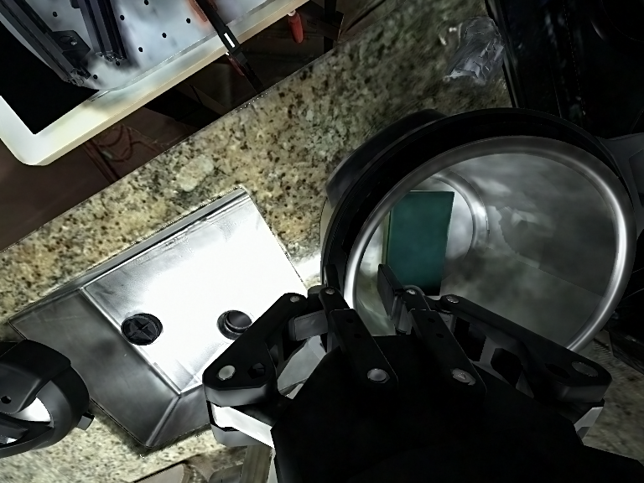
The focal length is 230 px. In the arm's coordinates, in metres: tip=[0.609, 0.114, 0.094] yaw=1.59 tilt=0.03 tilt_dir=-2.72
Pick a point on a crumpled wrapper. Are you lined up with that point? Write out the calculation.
Crumpled wrapper: at (475, 47)
Where the gripper would land: (342, 242)
Gap right in the picture ≈ 0.165 m
Gap up in the picture ≈ 0.222 m
Picture right, in the arm's axes = (cos(yaw), sin(yaw)) = (cos(1.59), sin(1.59)) = (-0.019, 1.000)
Picture up, in the arm's axes = (-sin(yaw), cos(yaw)) = (-1.000, -0.019)
Move = gap right × picture right + gap up × picture up = 0.165 × (-0.019, 1.000) + 0.222 × (-1.000, -0.019) = (-0.225, 0.161) m
New position = tip + move = (0.609, 0.114) + (-0.225, 0.161) = (0.384, 0.275) m
Distance to move = √((-0.225)² + 0.161²) = 0.277 m
Lined up (within 0.02 m)? 0.277 ≥ 0.02, so no
